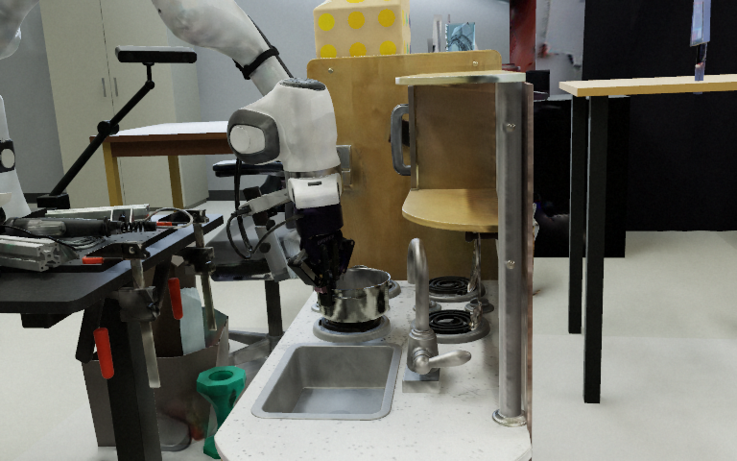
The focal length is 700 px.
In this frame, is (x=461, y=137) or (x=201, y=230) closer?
(x=461, y=137)

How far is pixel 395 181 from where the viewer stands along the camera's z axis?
142.9cm

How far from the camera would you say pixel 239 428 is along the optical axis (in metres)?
0.89

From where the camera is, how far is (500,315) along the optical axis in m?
0.85

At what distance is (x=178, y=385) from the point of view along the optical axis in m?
1.93

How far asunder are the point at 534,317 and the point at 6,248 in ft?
7.01

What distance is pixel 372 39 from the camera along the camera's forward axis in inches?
55.70

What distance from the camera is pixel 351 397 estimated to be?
1.10 m

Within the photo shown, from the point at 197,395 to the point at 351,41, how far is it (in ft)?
3.59

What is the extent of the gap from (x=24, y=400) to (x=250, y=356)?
751 millimetres

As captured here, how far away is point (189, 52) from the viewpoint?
61.70 inches

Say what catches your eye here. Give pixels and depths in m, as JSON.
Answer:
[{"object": "green faceted stand", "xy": [228, 381], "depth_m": 1.865}, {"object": "black handheld controller", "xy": [33, 224], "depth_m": 1.221}, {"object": "tap lever", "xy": [439, 361], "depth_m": 0.937}, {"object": "silver pot", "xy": [356, 290], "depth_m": 1.119}, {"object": "paper", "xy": [194, 313], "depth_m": 1.930}]

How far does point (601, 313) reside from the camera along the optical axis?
2.03m

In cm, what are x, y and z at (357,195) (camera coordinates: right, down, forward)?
(-2.3, -7.2, 144.7)

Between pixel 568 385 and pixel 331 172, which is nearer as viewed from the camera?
pixel 331 172

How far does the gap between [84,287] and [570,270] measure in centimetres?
193.6

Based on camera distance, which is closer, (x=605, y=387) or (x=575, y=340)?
(x=605, y=387)

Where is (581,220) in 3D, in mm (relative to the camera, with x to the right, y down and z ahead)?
(768, -36, 2538)
